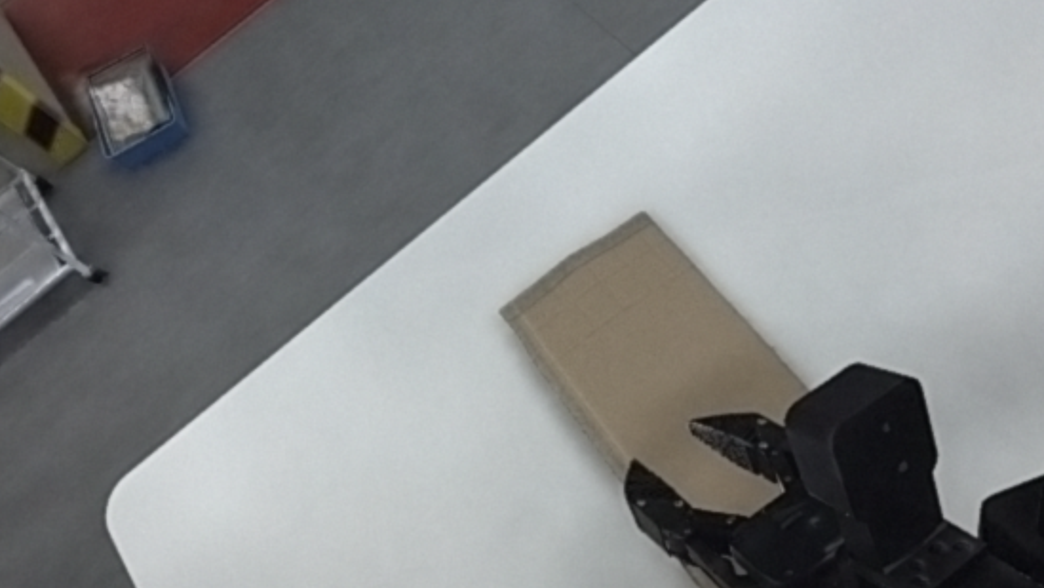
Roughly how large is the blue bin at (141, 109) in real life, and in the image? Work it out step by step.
Real span ≈ 22.8 cm
Edges: (95, 127), (172, 88)
Apparent span = √((172 − 95)² + (127 − 88)²) = 86 px
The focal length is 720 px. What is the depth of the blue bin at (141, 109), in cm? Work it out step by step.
Distance from the camera = focal length × real span ÷ apparent span = 720 × 22.8 ÷ 86 = 190.9 cm
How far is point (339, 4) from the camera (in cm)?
200.1
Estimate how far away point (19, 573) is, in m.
1.608
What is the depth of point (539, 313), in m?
0.644
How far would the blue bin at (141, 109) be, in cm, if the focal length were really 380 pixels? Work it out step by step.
Distance from the camera = focal length × real span ÷ apparent span = 380 × 22.8 ÷ 86 = 100.7 cm
